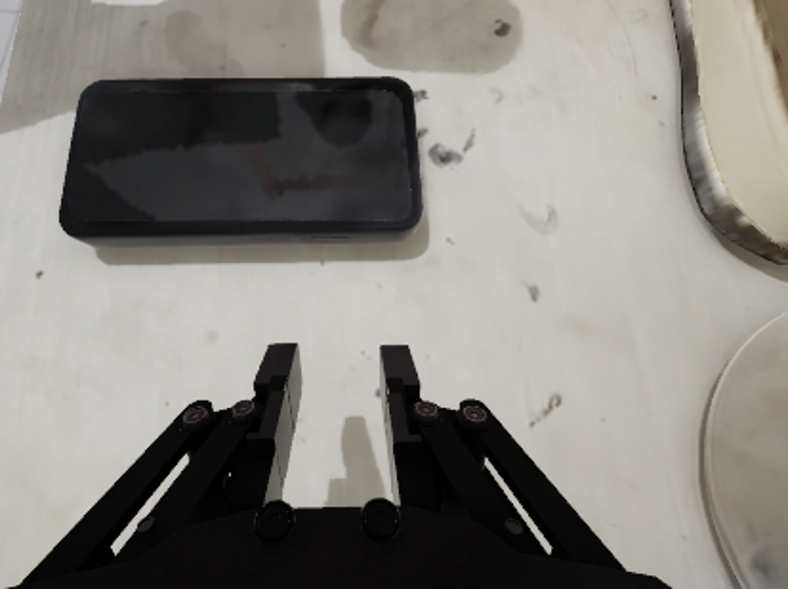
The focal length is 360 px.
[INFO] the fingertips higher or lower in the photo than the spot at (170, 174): lower
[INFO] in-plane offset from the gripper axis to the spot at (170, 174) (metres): 0.079 to the left and 0.044 up
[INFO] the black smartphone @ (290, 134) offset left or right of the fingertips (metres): 0.024 to the left
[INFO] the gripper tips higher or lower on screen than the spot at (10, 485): higher
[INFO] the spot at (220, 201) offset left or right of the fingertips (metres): 0.055 to the left
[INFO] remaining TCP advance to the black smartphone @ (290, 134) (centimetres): 9.3
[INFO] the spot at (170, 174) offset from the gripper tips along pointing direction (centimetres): 8.1
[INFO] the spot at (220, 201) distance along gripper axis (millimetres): 72
